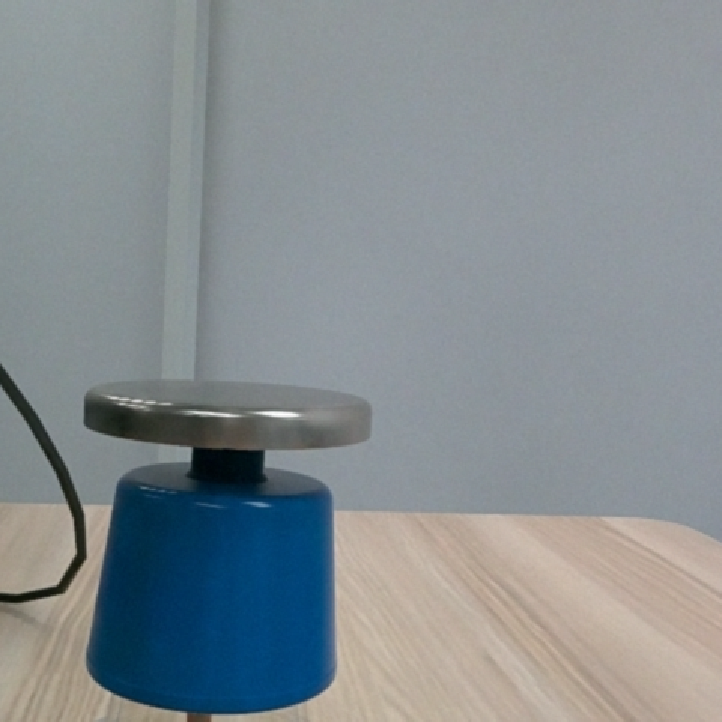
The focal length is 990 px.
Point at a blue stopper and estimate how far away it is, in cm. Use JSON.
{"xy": [220, 545], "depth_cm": 14.5}
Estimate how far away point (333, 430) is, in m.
0.147
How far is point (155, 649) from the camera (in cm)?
14.6
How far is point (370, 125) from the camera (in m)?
1.315
